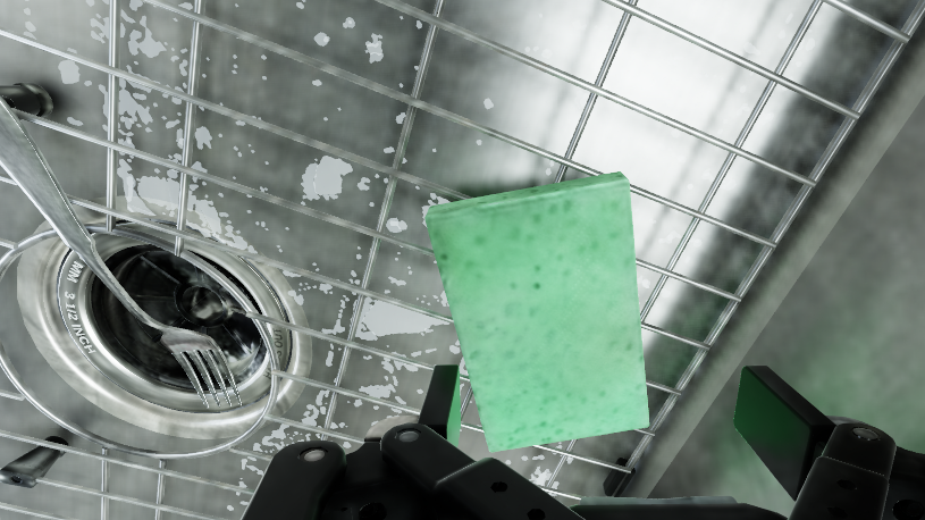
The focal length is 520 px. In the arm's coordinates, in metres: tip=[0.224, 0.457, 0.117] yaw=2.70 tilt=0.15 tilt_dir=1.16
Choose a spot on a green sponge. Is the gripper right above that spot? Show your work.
Green sponge: at (561, 300)
Spot straight below the gripper: (575, 311)
Gap right in the image ~ -0.006 m
Gap up in the image ~ 0.005 m
Image right, in the arm's axes = (cos(yaw), sin(yaw)) = (cos(2.70), sin(2.70)) = (-0.904, 0.427)
Image up, in the arm's axes = (-sin(yaw), cos(yaw)) = (-0.427, -0.904)
Move = gap right * image right + gap up * image up = -0.006 * (-0.904, 0.427) + 0.005 * (-0.427, -0.904) = (0.003, -0.007) m
Target = tip + move = (0.224, 0.457) + (0.003, -0.007) = (0.227, 0.450) m
Length of the move = sqrt(0.003**2 + (-0.007)**2) = 0.008 m
Lined up (within 0.02 m)? 0.008 < 0.02, so yes
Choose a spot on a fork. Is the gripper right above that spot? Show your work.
Fork: at (6, 139)
Spot straight below the gripper: (575, 311)
Gap right in the image ~ -0.201 m
Gap up in the image ~ 0.063 m
Image right, in the arm's axes = (cos(yaw), sin(yaw)) = (cos(2.70), sin(2.70)) = (-0.904, 0.427)
Image up, in the arm's axes = (-sin(yaw), cos(yaw)) = (-0.427, -0.904)
Move = gap right * image right + gap up * image up = -0.201 * (-0.904, 0.427) + 0.063 * (-0.427, -0.904) = (0.155, -0.143) m
Target = tip + move = (0.224, 0.457) + (0.155, -0.143) = (0.379, 0.314) m
Length of the move = sqrt(0.155**2 + (-0.143)**2) = 0.211 m
Lined up (within 0.02 m)? 0.211 >= 0.02, so no
